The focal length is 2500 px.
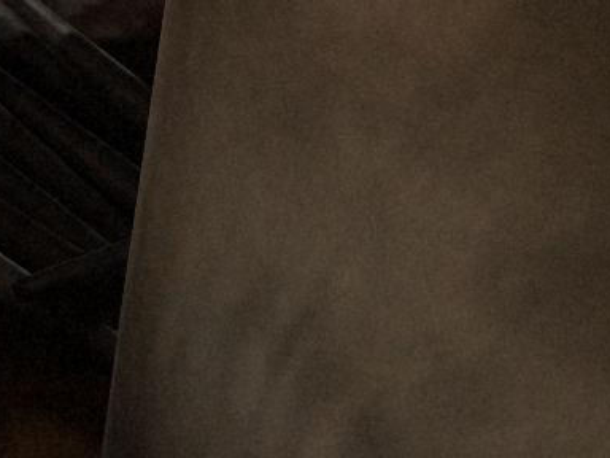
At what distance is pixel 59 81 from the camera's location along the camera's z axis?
3.509 feet

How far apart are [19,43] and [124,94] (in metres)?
0.060

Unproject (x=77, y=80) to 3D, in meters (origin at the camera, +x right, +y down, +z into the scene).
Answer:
(-0.097, -0.063, 1.067)

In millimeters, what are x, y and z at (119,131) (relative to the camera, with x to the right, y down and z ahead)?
(-77, -41, 1045)

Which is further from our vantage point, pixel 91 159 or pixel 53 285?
pixel 91 159

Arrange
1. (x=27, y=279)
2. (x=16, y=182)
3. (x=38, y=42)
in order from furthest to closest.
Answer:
(x=38, y=42)
(x=16, y=182)
(x=27, y=279)

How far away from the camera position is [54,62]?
107.5 centimetres

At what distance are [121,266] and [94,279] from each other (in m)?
0.012

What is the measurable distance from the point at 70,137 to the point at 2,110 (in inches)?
1.33

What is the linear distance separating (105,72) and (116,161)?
0.211 ft

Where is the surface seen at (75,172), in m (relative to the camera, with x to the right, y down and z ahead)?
(-0.094, -0.023, 1.023)

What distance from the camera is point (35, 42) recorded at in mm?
1085

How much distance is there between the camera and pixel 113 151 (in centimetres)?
102.7

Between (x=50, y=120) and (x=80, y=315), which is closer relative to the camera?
(x=80, y=315)

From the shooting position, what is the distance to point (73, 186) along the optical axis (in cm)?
101.4

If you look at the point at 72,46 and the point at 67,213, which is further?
the point at 72,46

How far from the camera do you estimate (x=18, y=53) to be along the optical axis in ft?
3.566

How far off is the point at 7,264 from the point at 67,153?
0.081m

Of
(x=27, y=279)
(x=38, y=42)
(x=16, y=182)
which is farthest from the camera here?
(x=38, y=42)

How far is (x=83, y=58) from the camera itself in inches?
42.56

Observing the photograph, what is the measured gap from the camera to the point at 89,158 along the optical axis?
40.43 inches

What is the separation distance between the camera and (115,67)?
107.1 cm
